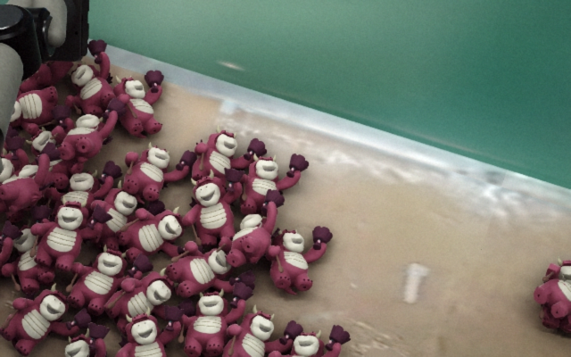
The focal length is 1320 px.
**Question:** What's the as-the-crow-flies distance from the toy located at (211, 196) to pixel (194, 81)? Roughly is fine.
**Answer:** 0.2 metres

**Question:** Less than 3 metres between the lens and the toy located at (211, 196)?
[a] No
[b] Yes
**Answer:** [b] Yes

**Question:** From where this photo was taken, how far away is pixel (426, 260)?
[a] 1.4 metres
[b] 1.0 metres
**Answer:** [a] 1.4 metres

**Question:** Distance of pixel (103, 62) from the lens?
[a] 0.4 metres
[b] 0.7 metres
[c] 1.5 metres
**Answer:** [c] 1.5 metres

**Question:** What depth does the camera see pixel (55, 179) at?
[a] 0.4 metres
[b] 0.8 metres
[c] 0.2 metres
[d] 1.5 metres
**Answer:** [d] 1.5 metres

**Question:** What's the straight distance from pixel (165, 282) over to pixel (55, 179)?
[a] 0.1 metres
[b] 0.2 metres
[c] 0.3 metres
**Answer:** [b] 0.2 metres

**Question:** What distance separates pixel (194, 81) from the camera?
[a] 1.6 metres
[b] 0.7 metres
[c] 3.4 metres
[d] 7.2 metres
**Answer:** [a] 1.6 metres

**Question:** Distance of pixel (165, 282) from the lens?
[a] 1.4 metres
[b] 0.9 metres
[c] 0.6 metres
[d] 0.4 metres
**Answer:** [a] 1.4 metres

